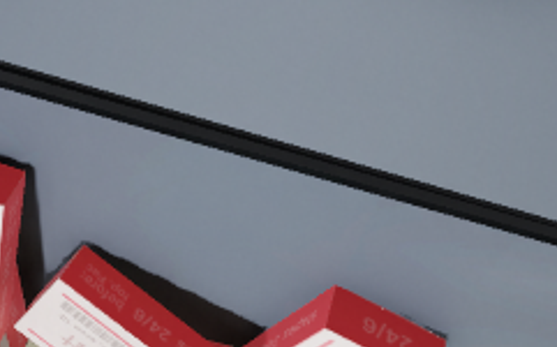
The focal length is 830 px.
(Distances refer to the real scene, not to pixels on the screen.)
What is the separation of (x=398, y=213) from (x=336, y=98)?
42 mm

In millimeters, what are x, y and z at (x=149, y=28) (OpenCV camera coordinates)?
(-26, -29, 165)

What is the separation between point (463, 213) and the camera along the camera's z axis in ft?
0.643

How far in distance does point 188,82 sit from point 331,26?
0.123 ft

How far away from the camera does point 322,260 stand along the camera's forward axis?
22.4 cm

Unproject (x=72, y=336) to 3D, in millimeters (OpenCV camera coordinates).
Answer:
(-63, 50, 253)

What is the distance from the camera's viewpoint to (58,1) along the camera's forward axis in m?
0.164

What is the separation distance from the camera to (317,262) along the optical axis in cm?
22.6

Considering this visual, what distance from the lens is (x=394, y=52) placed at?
15.6 cm

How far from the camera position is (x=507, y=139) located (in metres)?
0.169

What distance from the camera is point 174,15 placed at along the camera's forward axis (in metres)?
0.161

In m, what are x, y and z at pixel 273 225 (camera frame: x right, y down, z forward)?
(-0.001, 0.013, 0.216)

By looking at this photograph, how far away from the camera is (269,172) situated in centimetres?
19.7

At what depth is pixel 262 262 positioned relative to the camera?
0.233 metres

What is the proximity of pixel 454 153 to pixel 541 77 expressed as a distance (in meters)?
0.029

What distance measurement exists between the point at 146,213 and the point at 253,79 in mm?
69
